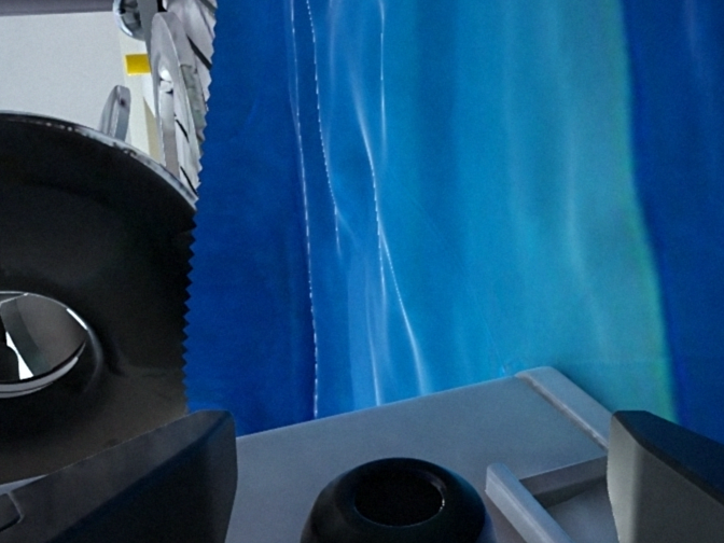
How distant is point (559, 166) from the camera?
0.646 ft

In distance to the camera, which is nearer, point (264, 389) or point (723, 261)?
point (723, 261)

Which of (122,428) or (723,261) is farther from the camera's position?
(122,428)

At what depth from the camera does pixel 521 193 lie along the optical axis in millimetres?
214

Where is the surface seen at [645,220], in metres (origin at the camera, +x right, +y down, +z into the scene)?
(0.054, -0.010, 0.171)

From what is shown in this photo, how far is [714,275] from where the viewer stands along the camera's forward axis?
156 millimetres

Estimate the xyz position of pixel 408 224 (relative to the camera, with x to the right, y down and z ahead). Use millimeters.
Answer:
(14, -14, 273)

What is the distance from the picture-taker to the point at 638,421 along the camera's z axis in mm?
103

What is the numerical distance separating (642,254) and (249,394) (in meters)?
0.285

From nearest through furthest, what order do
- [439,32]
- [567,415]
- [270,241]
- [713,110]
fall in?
[713,110] < [567,415] < [439,32] < [270,241]

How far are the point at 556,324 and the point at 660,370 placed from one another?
39 mm

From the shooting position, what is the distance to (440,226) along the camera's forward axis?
0.857 feet

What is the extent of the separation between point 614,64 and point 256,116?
0.829 ft

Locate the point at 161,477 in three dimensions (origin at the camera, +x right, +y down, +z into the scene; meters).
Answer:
(-0.019, 0.020, 0.088)

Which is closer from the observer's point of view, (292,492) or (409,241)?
(292,492)

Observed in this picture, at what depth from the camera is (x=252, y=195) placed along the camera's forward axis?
41.4 cm

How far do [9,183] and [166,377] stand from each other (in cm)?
13.9

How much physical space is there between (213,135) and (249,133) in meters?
0.016

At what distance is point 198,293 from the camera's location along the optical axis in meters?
0.422

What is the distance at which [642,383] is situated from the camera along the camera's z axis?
0.178 metres

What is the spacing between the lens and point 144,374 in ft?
1.685

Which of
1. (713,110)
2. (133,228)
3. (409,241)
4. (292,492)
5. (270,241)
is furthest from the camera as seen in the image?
(133,228)

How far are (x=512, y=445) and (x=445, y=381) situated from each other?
92mm
